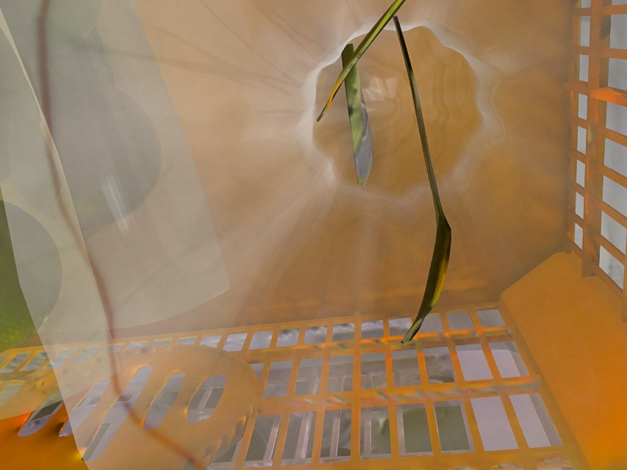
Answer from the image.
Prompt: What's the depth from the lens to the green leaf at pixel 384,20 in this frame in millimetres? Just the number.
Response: 156

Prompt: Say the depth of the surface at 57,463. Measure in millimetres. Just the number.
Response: 215

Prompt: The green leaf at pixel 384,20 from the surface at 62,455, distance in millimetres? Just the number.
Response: 196

